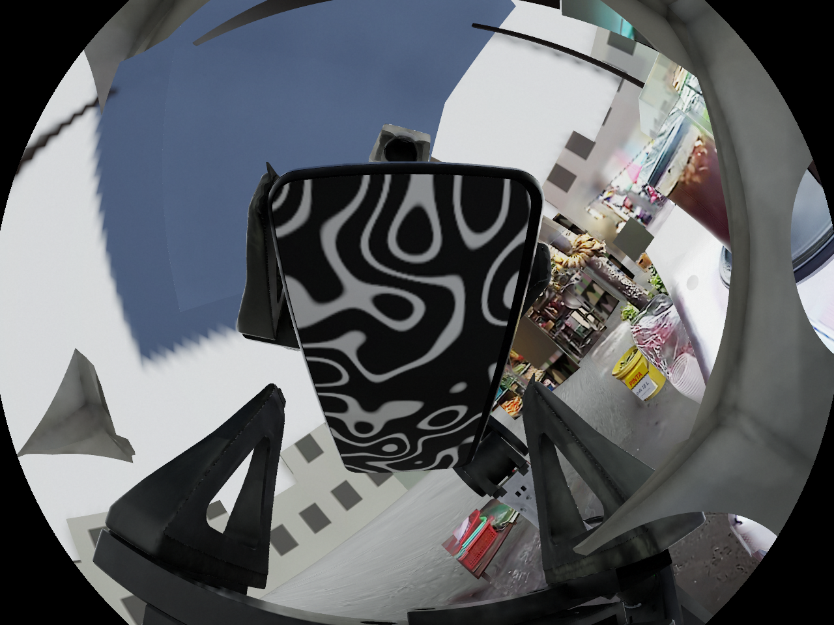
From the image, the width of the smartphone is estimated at 7.0 cm.
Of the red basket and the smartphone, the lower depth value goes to the smartphone.
